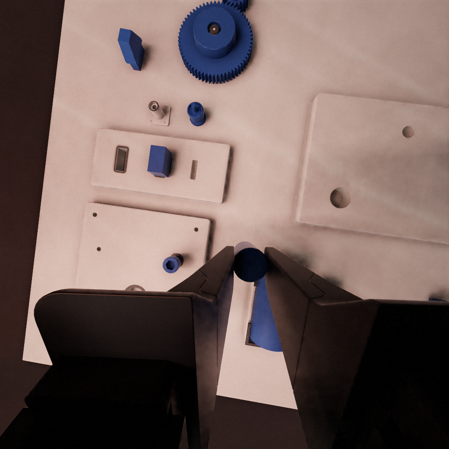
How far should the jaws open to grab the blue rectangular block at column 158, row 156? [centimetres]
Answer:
Approximately 1.9 centimetres.
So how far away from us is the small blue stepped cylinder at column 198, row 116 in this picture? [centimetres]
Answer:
Approximately 17.4 centimetres.
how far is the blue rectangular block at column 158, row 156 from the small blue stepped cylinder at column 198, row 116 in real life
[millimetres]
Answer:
Approximately 48 millimetres.
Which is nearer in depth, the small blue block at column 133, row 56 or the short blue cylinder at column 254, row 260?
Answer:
The short blue cylinder.
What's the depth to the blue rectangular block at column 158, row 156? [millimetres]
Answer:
Approximately 167 millimetres.
